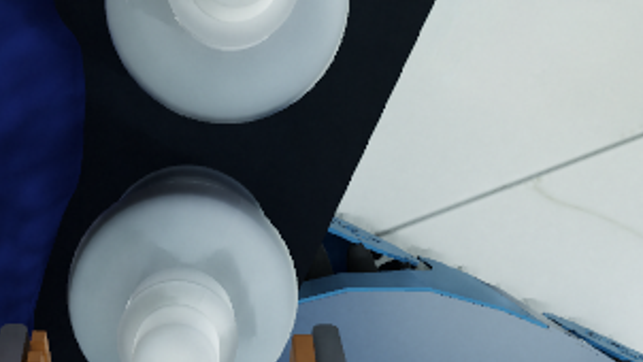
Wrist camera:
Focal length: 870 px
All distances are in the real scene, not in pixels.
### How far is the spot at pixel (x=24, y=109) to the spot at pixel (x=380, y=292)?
roughly 54.8 cm

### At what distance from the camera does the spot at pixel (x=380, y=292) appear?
roughly 72.4 cm

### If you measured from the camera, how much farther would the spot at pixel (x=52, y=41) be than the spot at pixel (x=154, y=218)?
roughly 5.4 cm

